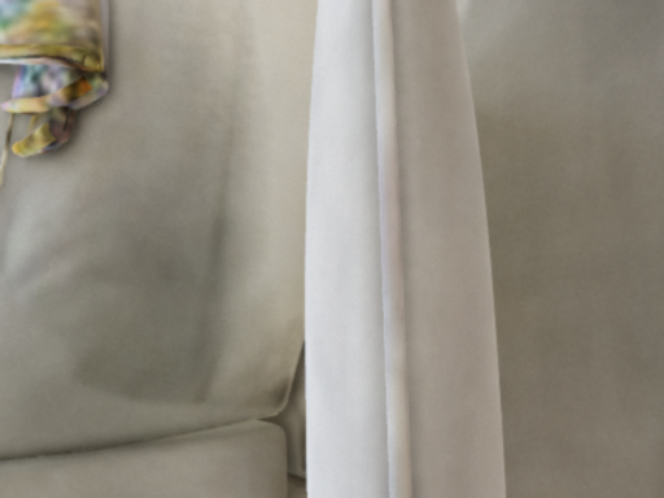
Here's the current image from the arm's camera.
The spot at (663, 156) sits 340 mm from the camera.
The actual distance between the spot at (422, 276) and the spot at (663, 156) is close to 314 mm.
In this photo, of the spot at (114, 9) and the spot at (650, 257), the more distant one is the spot at (114, 9).
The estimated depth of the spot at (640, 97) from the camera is 356 mm.
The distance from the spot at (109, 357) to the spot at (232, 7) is 392 mm.
